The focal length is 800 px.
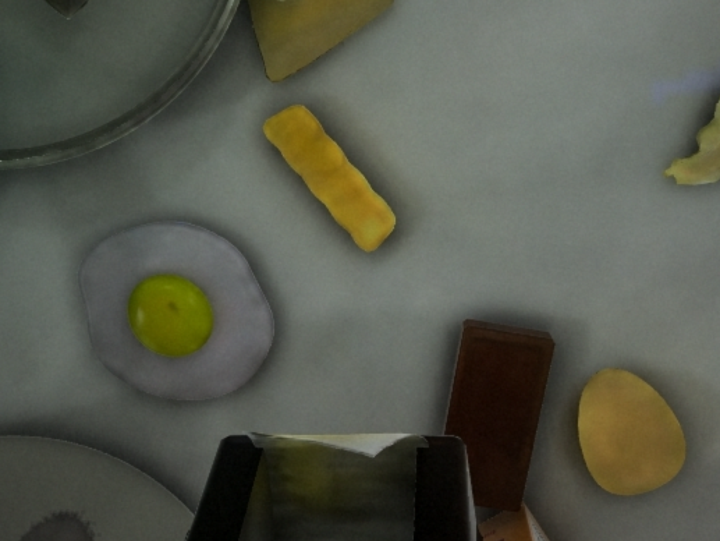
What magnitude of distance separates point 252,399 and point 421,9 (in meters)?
0.152

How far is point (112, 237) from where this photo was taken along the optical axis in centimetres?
28.6

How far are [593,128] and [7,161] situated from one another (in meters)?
0.189

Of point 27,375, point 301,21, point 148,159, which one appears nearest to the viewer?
point 301,21

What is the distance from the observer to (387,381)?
296mm

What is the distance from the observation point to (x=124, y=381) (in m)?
0.298

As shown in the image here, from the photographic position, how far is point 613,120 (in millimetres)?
267

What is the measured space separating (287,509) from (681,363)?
20.4 cm

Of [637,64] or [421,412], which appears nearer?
[637,64]

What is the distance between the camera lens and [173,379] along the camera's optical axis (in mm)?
296

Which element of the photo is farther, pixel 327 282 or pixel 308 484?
pixel 327 282

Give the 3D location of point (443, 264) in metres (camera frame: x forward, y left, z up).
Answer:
(0.283, -0.030, 0.002)

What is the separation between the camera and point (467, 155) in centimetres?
27.3

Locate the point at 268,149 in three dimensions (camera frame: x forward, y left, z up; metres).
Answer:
(0.278, 0.032, 0.042)

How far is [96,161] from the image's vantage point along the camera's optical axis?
28.4 cm

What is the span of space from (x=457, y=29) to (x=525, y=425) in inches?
5.48

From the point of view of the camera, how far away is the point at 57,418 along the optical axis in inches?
12.17
